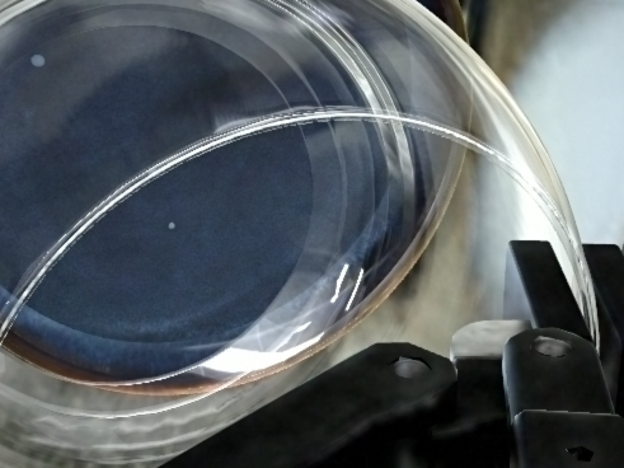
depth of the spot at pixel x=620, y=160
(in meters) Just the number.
0.337
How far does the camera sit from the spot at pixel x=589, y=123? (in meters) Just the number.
0.352
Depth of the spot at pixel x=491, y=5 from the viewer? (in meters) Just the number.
0.406
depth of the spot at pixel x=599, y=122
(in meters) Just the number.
0.347
